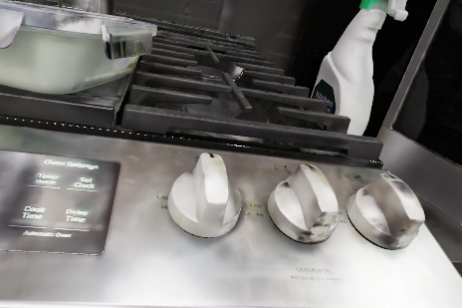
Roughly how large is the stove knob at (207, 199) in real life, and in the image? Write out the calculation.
Actual span ~ 5.1 cm
Endpoints: (182, 174), (234, 226)
Apparent span = sqrt((234 - 182)**2 + (226 - 174)**2) = 74 px
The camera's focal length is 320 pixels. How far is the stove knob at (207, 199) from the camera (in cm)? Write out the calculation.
Depth = focal length * actual span / apparent span = 320 * 5.1 / 74 = 22.1 cm
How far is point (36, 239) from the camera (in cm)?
18.6
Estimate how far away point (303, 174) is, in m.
0.227
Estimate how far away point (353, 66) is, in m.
0.430
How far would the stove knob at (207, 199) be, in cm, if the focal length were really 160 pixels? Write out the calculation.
Depth = focal length * actual span / apparent span = 160 * 5.1 / 74 = 11.0 cm
